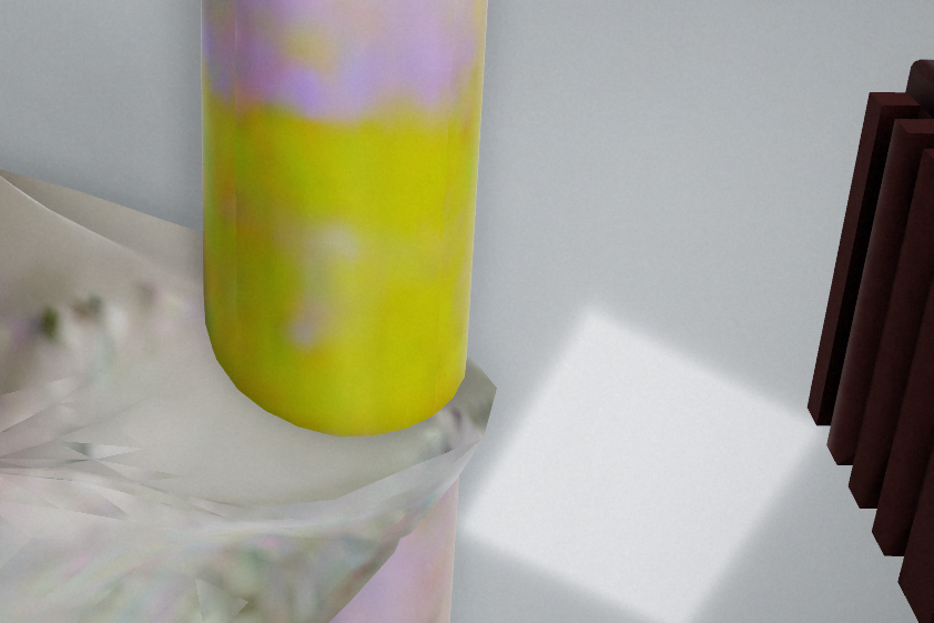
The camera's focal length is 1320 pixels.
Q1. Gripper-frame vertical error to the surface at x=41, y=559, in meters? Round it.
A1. The TCP, moving up or down in gripper coordinates to center on the surface at x=41, y=559, needs to go 0.05 m down.

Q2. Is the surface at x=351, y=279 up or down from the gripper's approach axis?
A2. For pointing at the surface at x=351, y=279, the required vertical shift in the gripper frame is down.

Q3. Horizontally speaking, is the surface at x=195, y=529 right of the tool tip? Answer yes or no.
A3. no

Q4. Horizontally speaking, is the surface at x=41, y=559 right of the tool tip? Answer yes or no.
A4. no

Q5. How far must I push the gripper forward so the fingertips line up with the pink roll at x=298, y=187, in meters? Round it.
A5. Looks like 0.06 m.

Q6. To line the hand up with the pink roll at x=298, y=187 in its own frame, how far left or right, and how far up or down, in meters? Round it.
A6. The gripper should go 0.01 m left and 0.02 m down.

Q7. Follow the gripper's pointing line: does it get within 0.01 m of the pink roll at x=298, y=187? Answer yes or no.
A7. no

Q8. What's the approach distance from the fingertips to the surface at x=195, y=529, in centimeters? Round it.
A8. About 4 cm, forward only.

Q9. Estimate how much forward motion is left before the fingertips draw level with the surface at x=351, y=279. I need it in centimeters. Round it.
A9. Around 5 cm forward.

